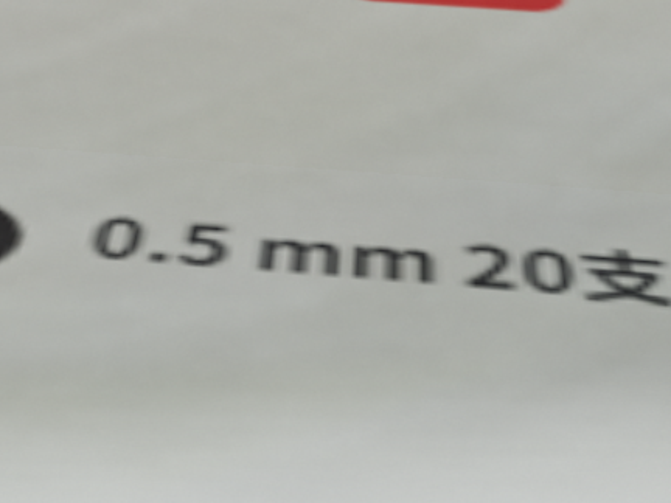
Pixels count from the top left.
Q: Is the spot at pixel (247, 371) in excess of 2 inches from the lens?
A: yes
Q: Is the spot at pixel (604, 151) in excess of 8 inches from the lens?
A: no
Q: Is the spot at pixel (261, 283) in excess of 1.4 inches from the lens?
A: yes
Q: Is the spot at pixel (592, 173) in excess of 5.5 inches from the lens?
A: no
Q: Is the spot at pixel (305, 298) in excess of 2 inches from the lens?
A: yes
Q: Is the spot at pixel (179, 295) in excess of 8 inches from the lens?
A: no
